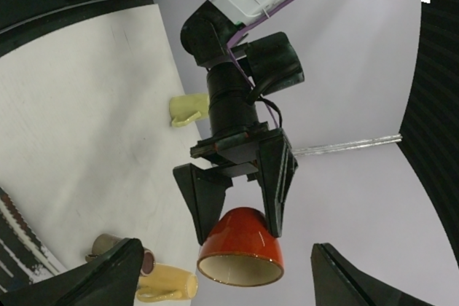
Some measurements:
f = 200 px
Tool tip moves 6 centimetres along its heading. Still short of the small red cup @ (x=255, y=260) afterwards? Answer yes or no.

Yes.

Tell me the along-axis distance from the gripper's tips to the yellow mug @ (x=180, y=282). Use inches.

Approx. 8.0 inches.

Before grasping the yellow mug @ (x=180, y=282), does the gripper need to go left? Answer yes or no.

Yes.

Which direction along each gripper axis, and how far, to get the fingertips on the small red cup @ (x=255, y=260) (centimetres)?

2.0 centimetres right / 4.6 centimetres down / 7.3 centimetres forward.

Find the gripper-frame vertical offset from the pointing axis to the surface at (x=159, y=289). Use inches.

8.8 inches down.

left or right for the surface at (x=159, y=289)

Left.

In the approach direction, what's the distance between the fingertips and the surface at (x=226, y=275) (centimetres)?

Approx. 6.1 centimetres.

